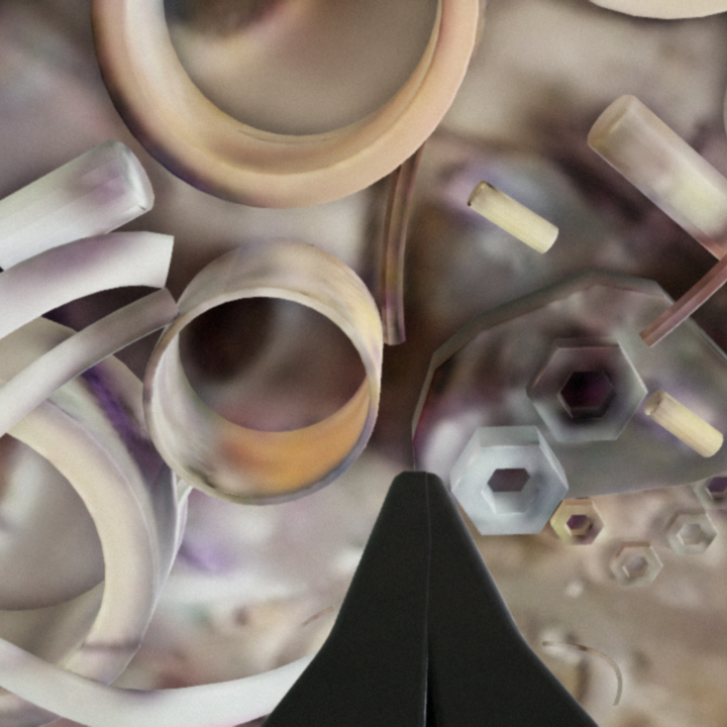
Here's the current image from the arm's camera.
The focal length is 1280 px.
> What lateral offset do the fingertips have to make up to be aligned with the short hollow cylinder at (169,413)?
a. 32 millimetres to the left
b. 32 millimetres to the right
a
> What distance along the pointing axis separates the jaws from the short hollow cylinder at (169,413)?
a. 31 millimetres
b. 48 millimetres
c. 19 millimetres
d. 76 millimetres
a
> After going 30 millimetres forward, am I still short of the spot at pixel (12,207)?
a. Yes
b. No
a
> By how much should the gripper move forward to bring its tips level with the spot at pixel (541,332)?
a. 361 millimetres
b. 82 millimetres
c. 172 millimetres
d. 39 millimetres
d
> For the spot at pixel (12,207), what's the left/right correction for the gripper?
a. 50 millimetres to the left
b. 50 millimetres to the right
a
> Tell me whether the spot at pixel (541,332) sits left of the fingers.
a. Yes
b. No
b
